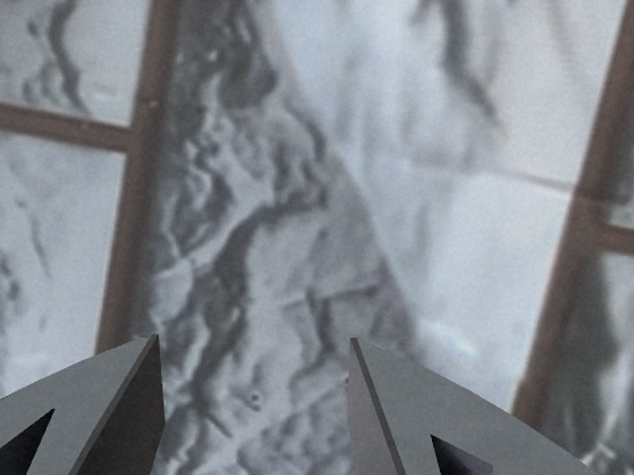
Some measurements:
Question: Looking at this photo, what's the depth of the spot at pixel x=222, y=45?
Answer: I'd estimate 19.7cm.

Question: What's the depth to the spot at pixel x=544, y=99?
Answer: The camera is 20.0cm from the spot at pixel x=544, y=99.

Question: Estimate the distance between the camera and the spot at pixel x=464, y=161.
Answer: 20.2cm, roughly.

Question: What's the distance between the spot at pixel x=416, y=137 and the spot at pixel x=222, y=45?
Answer: Somewhere around 4.3cm.

Question: Depth reading at the spot at pixel x=333, y=8?
Answer: It's 19.5cm away.

Question: Camera distance of the spot at pixel x=416, y=137?
Answer: The camera is 20.1cm from the spot at pixel x=416, y=137.

Question: What is the depth value of the spot at pixel x=181, y=211?
Answer: Roughly 20.5cm from the viewpoint.

